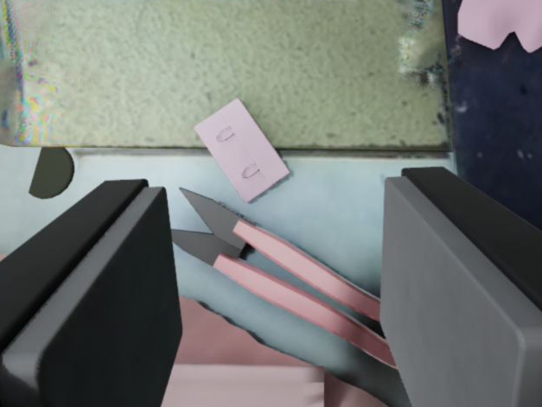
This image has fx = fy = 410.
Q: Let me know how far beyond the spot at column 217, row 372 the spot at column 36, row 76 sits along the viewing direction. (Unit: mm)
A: approximately 23 mm
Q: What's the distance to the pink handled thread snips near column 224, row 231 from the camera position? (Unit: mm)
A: approximately 143 mm
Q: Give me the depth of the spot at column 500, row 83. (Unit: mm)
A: approximately 145 mm
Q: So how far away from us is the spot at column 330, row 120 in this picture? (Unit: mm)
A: approximately 149 mm
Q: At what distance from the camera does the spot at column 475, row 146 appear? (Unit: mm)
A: approximately 145 mm
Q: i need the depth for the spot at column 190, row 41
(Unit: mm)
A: approximately 150 mm
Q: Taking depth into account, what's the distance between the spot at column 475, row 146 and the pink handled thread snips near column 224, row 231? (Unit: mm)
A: approximately 95 mm
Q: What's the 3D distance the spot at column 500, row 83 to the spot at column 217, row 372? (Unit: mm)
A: approximately 138 mm
